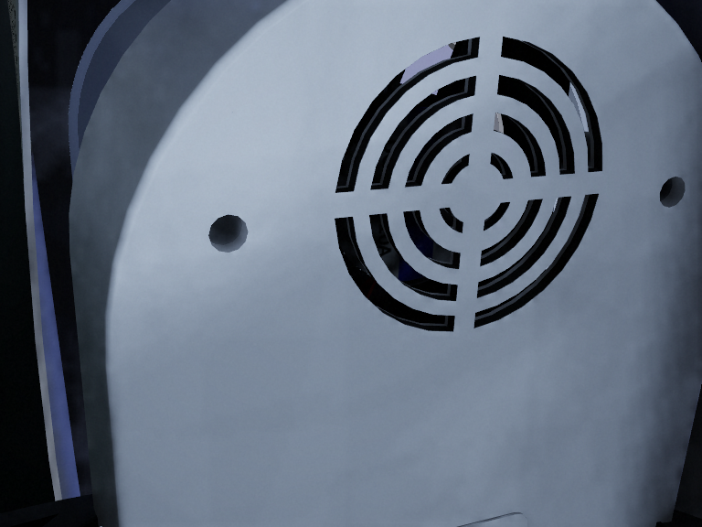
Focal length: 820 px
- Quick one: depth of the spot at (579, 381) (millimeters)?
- 91 mm
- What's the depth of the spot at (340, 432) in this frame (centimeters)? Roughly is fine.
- 8 cm
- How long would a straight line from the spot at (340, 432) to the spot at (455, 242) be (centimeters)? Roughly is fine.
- 2 cm
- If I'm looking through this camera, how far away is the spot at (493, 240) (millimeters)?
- 80 mm
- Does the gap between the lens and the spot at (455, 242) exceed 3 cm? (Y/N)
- Y
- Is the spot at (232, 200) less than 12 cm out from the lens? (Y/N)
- Y
